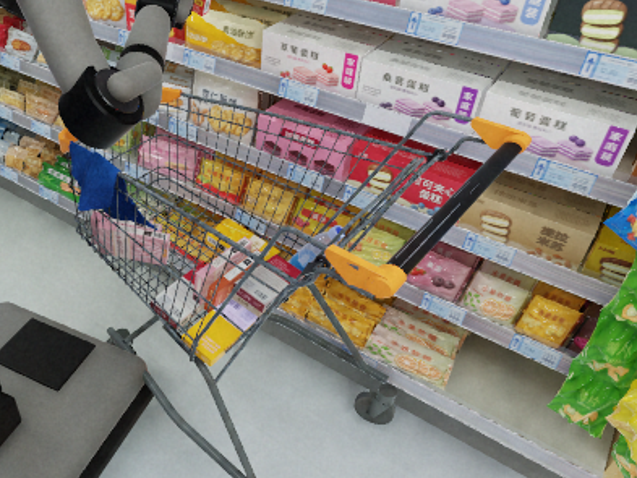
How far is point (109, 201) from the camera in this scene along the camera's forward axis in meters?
1.04

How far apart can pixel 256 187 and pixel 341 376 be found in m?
0.58

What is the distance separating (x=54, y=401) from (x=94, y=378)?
0.10m

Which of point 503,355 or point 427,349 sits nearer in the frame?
point 427,349

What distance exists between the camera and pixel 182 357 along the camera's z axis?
165.2 centimetres

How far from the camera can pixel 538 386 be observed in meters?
1.54

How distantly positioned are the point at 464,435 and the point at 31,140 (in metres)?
1.66

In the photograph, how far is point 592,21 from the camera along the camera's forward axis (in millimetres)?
972

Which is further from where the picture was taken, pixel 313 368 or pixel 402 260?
pixel 313 368

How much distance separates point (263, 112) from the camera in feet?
4.00

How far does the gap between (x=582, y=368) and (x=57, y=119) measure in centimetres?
156.3

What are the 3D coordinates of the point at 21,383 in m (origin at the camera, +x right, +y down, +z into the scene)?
(-0.680, 0.334, 1.275)

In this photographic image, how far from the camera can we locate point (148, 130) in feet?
5.86

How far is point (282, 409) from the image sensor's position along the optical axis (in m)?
1.57

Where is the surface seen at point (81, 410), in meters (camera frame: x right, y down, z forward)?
(-0.522, 0.381, 1.248)

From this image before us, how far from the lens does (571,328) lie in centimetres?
132.0

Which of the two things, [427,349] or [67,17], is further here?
[427,349]
